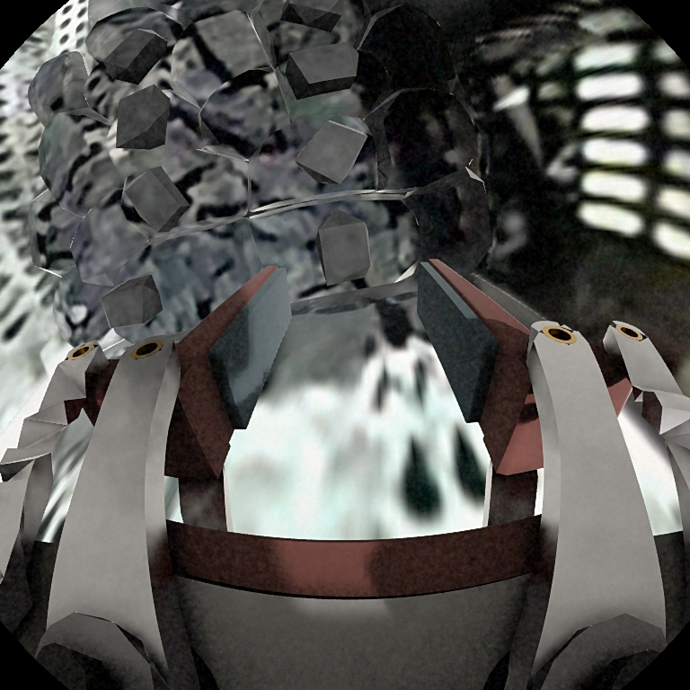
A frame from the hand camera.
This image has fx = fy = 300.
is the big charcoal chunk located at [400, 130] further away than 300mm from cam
No.
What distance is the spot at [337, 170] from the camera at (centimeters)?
13.3cm.
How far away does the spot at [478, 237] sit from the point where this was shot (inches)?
6.7in.
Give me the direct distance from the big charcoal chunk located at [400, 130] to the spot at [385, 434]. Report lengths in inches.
6.2in.
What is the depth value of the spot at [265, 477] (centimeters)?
8.2cm.
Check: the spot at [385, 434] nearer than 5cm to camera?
No.
